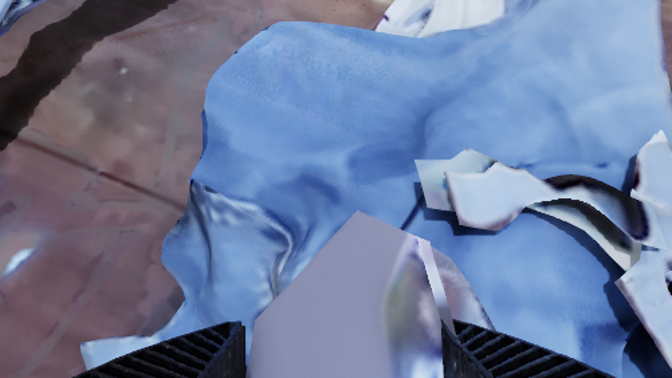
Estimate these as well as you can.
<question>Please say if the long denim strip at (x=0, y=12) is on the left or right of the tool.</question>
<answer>Left.</answer>
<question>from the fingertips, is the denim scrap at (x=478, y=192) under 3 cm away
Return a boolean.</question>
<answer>False</answer>
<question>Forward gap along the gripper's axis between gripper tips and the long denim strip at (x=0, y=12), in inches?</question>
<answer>Approximately 2.3 in.</answer>
